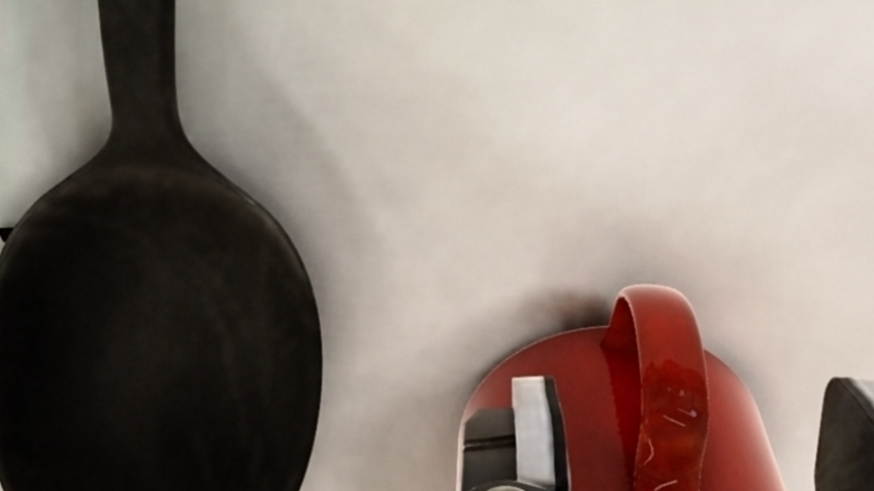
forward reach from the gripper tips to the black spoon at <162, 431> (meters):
0.084
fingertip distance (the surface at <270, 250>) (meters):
0.109
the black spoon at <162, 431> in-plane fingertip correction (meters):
left: 0.110, down: 0.041
